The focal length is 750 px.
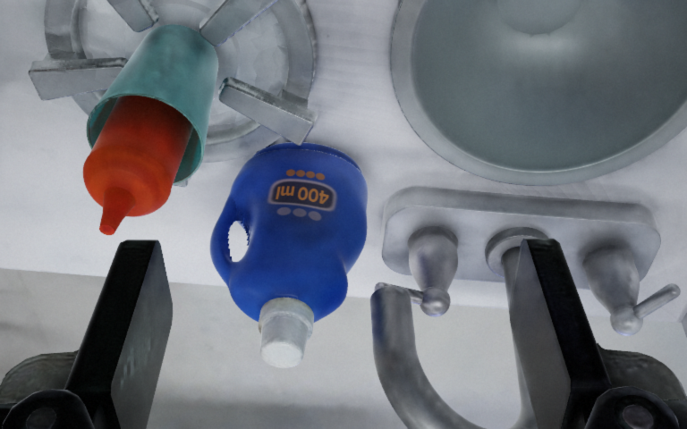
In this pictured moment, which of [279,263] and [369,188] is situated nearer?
[279,263]

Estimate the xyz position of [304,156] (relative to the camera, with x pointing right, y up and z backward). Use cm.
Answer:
(-2.0, 3.0, -39.1)

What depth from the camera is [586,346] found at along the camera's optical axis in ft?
0.39

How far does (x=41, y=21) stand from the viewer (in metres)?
0.37

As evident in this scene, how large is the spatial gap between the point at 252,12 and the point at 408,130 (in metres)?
0.11

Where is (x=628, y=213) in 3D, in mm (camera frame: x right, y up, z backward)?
(160, 1, -421)

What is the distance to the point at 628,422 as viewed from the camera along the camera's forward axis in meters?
0.11

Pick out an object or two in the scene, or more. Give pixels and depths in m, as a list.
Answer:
- faucet handle (615, 264): 0.417 m
- blue detergent bottle (290, 253): 0.346 m
- faucet spout (409, 397): 0.313 m

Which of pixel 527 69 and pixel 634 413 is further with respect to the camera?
pixel 527 69

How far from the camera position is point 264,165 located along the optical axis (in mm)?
386

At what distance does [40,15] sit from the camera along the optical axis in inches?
14.38

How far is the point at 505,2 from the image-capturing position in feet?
1.35

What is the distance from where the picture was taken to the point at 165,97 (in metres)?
0.30

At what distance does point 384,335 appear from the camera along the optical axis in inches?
13.04

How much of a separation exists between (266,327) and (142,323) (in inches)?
7.98

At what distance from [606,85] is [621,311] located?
12.5 centimetres

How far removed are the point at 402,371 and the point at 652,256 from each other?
0.639 ft

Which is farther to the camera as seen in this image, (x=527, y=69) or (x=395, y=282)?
(x=395, y=282)
